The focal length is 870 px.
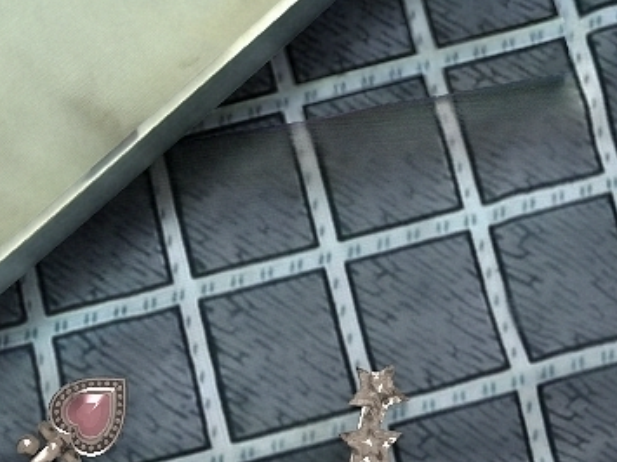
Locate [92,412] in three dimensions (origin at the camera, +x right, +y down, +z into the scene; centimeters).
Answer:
(-5.3, 4.5, 21.5)

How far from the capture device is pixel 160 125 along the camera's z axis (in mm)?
196

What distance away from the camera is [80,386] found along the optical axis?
0.218 meters

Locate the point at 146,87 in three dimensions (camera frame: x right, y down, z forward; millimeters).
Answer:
(-42, -38, 225)

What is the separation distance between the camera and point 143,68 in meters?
0.226

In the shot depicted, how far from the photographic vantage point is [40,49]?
224 millimetres

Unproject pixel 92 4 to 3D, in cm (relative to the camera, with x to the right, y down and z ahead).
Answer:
(-5.7, -6.0, 22.6)

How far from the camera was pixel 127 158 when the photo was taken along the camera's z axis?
19.8 cm

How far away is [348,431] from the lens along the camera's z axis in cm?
21.9

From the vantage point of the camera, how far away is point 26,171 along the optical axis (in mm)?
221

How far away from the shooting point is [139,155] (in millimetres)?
205

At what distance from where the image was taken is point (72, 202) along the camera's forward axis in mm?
191
